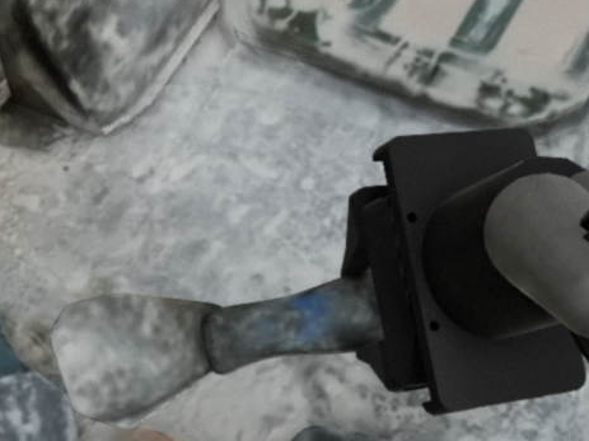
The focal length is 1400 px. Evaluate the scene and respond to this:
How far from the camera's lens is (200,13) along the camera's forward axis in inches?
34.70

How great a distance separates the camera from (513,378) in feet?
1.666

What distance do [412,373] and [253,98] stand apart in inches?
14.39

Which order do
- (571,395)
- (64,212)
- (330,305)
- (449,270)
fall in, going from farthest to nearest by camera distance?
1. (64,212)
2. (571,395)
3. (330,305)
4. (449,270)

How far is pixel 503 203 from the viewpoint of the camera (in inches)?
17.94

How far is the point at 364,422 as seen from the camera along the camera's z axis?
2.374ft

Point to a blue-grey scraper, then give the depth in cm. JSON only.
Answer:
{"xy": [19, 428], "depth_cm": 72.0}

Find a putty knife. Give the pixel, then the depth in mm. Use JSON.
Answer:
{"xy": [164, 355], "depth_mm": 618}

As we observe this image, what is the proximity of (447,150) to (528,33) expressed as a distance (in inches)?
13.31

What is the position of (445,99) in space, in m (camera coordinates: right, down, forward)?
(0.088, -0.070, 0.812)

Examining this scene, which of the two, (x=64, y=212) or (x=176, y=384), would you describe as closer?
(x=176, y=384)

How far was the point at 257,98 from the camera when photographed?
33.29 inches

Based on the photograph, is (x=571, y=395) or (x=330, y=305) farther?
(x=571, y=395)

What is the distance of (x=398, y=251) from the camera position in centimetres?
50.8

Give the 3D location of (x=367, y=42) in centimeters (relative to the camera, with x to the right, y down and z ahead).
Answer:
(4.3, -10.7, 83.8)

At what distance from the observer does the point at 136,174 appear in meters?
0.817

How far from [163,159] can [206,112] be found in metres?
0.042

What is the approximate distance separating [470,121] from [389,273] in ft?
1.020

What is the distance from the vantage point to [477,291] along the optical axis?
0.479 m
